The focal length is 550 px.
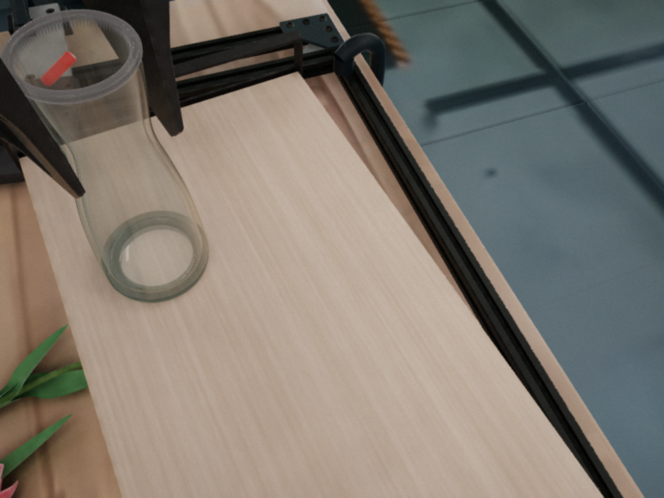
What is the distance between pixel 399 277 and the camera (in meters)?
0.316

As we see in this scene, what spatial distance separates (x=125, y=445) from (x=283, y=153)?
19.8 centimetres

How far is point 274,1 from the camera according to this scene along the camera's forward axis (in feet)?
2.283

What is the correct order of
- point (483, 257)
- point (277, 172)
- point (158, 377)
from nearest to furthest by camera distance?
point (158, 377) → point (277, 172) → point (483, 257)

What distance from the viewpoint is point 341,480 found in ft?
0.840

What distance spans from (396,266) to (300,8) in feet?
1.611

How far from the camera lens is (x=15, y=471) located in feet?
1.284

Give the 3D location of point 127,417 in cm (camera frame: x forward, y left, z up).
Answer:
(26.8, 10.0, -8.2)

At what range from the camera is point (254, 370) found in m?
0.283

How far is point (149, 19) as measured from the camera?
0.195m

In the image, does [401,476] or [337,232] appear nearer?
[401,476]

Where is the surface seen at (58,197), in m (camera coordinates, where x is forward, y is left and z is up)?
(0.337, 0.167, 0.032)

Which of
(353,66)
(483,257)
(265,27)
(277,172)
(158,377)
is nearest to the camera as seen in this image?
(158,377)

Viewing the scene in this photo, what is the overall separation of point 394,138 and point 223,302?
31.3 centimetres

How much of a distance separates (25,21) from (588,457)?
26.68 inches

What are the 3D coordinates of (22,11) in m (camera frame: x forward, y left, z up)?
(0.597, 0.333, 0.257)

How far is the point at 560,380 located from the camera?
1.446 feet

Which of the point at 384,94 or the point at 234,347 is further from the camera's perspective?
the point at 384,94

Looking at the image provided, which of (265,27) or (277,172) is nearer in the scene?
(277,172)

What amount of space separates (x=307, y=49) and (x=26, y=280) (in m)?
0.375

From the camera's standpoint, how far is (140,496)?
0.250m

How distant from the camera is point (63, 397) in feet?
1.379

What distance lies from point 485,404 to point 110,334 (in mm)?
198
